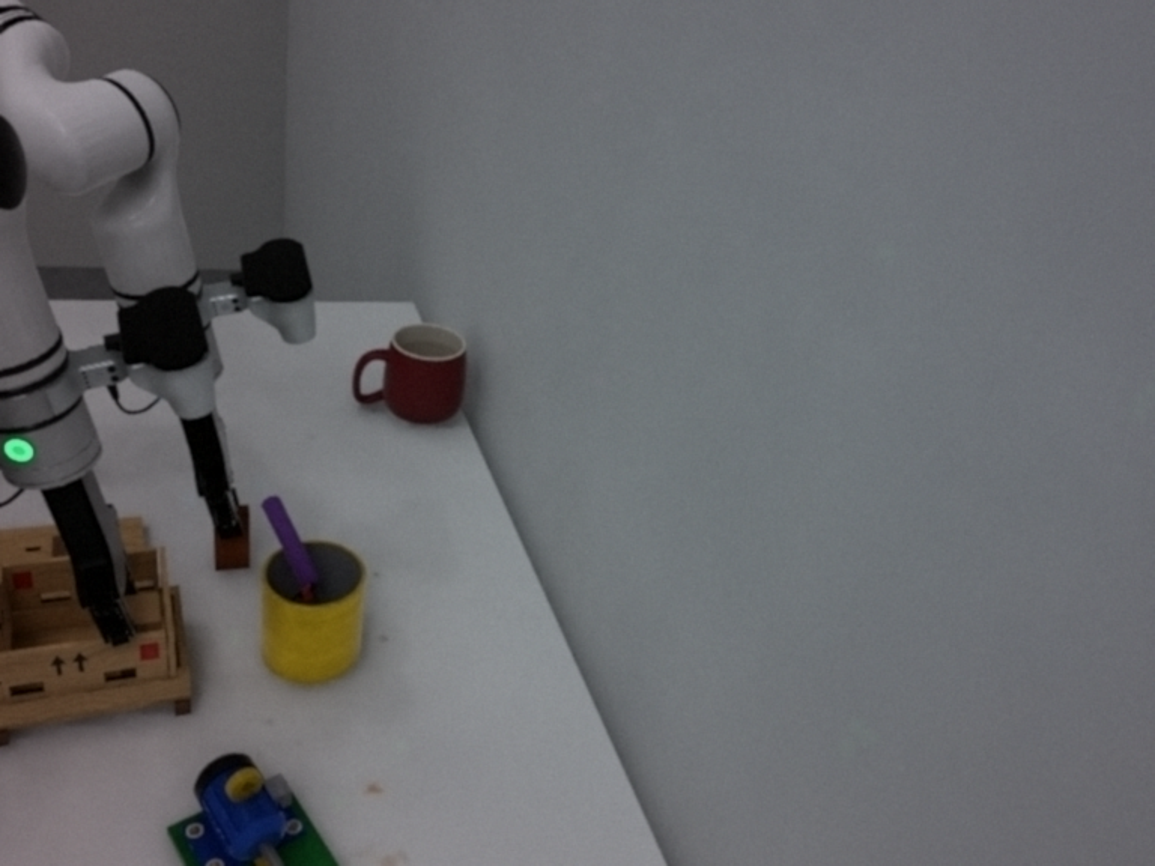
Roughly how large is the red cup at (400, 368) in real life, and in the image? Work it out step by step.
Physical size ≈ 11.6 cm
Edges: (357, 360), (466, 382)
Size in the image = √((466 − 357)² + (382 − 360)²) = 111 px
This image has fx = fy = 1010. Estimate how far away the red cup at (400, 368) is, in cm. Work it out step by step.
Distance = focal length × physical size ÷ size in the image = 1010 × 11.6 ÷ 111 = 105.5 cm
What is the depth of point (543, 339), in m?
0.900
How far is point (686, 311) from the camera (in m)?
0.647
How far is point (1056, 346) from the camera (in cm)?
37.6
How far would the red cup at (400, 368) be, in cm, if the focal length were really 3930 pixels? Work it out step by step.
Distance = focal length × physical size ÷ size in the image = 3930 × 11.6 ÷ 111 = 410.7 cm
